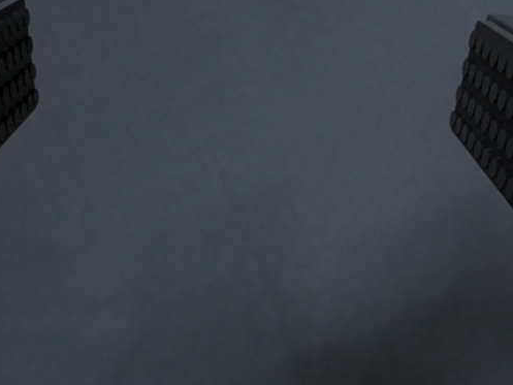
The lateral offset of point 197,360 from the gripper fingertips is 2.0 cm to the left.
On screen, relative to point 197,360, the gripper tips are higher.
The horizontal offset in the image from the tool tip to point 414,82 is 8.0 cm to the right.
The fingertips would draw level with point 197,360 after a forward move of 11.3 cm.
